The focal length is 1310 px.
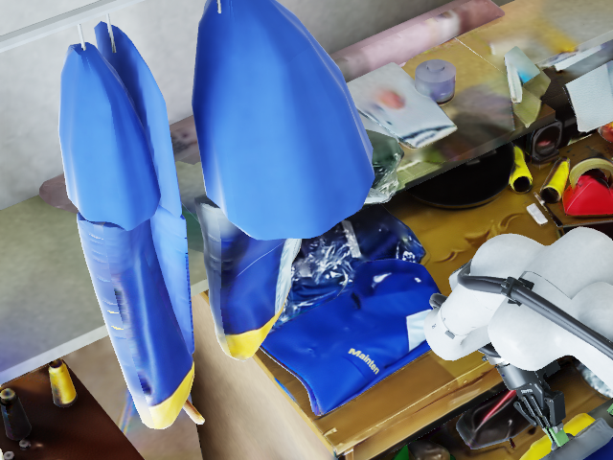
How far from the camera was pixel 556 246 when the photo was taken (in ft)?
5.986

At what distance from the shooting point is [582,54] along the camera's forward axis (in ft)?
9.385

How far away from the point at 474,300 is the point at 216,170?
0.453m

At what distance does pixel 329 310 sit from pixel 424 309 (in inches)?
7.00

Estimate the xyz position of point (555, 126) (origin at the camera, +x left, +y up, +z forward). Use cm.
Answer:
(-52.7, 21.8, 278.2)

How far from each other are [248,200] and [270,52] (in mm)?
209

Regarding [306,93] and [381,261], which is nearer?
[306,93]

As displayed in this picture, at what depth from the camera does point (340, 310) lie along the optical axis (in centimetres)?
246.3

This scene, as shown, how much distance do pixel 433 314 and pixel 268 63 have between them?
62.8 cm

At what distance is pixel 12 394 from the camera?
2.429 m

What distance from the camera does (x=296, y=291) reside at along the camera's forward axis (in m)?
2.502

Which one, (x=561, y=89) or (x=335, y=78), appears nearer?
(x=335, y=78)

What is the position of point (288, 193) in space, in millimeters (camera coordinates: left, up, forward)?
(24, 51, 1807)

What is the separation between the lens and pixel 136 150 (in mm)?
1768

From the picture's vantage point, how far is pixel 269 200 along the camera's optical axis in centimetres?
181.5

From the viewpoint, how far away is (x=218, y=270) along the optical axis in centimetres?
200.8

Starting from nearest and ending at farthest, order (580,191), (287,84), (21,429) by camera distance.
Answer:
(287,84) < (21,429) < (580,191)
